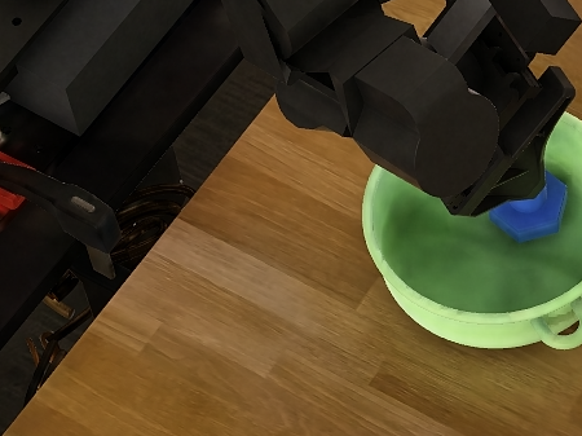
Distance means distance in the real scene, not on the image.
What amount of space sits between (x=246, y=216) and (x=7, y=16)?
18.9 cm

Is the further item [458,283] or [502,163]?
[458,283]

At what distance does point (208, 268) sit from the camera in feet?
5.579

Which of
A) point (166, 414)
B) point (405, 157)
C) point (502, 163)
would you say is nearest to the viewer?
point (405, 157)

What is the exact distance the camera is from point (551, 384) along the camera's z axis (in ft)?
5.349

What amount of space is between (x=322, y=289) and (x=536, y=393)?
0.482ft

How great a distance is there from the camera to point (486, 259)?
1678 mm

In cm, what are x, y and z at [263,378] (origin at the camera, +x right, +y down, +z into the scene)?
(-1.6, 9.4, 165.5)

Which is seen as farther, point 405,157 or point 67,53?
point 67,53

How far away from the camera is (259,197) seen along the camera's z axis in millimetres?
1724

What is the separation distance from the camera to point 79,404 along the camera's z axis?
1660mm

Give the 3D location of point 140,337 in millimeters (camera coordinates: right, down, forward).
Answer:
(-90, 71, 1680)

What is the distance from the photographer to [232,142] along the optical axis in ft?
8.601

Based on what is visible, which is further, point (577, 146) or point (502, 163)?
point (577, 146)

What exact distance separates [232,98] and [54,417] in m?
1.021

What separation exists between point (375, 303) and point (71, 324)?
231 millimetres

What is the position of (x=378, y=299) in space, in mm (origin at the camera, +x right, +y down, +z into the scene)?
(52, 48, 1675)

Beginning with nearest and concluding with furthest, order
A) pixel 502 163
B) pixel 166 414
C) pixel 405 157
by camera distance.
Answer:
pixel 405 157
pixel 502 163
pixel 166 414

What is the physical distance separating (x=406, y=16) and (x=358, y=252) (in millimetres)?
178

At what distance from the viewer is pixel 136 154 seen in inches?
68.48

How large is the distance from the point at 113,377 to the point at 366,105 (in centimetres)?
31.5

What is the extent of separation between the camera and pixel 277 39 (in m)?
1.425

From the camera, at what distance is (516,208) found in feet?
5.496
